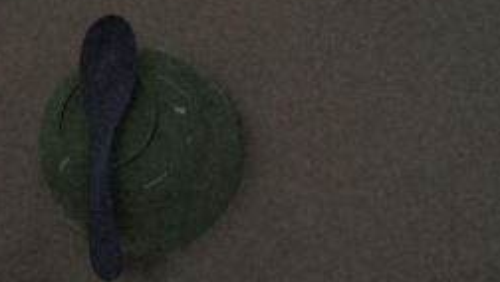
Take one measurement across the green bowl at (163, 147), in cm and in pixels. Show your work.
Actual span ≈ 12.7 cm
Opposite edges: (179, 56), (179, 247)
Span in pixels = 247 − 56 = 191 px
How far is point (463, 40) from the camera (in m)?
0.340
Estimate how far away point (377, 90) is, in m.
0.339
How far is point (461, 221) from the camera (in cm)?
30.6
